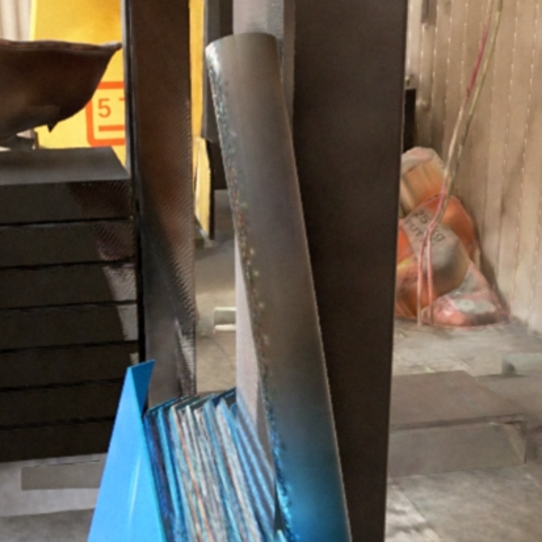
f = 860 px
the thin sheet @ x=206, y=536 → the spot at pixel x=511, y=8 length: 142 cm.
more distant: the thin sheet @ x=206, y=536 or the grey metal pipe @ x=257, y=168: The thin sheet.
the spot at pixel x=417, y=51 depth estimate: 200 cm.
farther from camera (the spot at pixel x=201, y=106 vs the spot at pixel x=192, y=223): The spot at pixel x=201, y=106.
